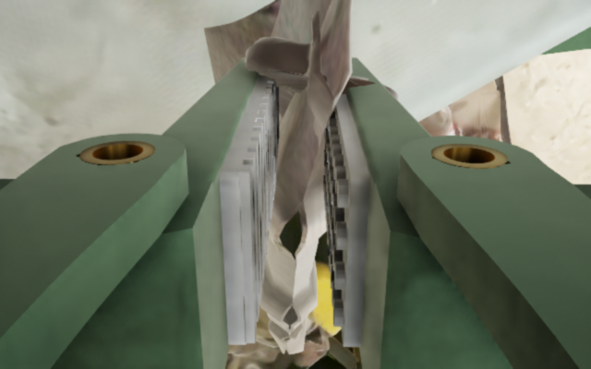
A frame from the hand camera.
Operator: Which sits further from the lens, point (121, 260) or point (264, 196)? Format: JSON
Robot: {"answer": "point (264, 196)"}
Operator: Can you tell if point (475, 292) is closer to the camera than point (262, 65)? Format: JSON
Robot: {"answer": true}
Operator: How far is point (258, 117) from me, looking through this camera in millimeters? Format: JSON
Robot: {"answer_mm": 76}
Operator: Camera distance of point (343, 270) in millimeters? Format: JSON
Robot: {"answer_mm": 62}
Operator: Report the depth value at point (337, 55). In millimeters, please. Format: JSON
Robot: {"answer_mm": 85}
